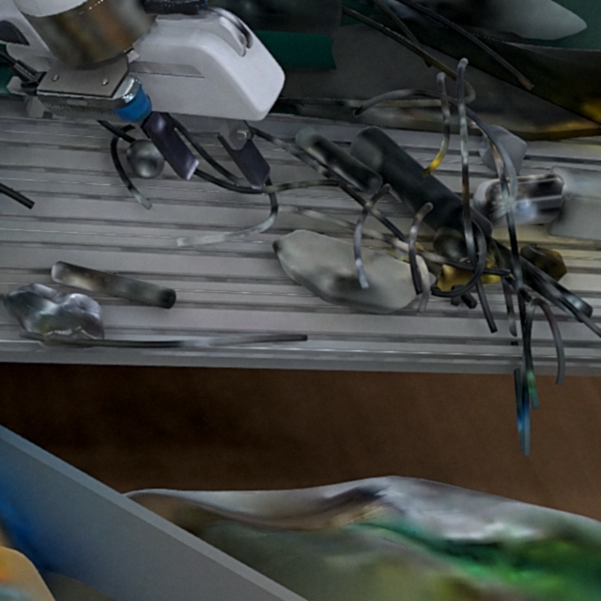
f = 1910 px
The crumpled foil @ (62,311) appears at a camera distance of 1.31 m.
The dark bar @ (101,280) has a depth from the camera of 1.36 m.
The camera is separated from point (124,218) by 1.45 m.
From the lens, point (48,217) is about 1.43 m away.
